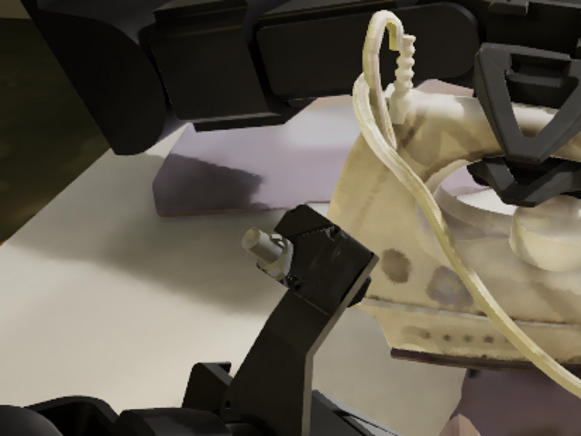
[request] Can you tell me which is farther away, the cream iron cord near 368,119 or the point at 90,189?
[reply] The point at 90,189
[request] Can you see whether the point at 162,43 or the point at 543,48 is farther from the camera?
[reply] The point at 162,43
[request] the camera and the point at 316,79 more than 400mm apart?
[reply] Yes
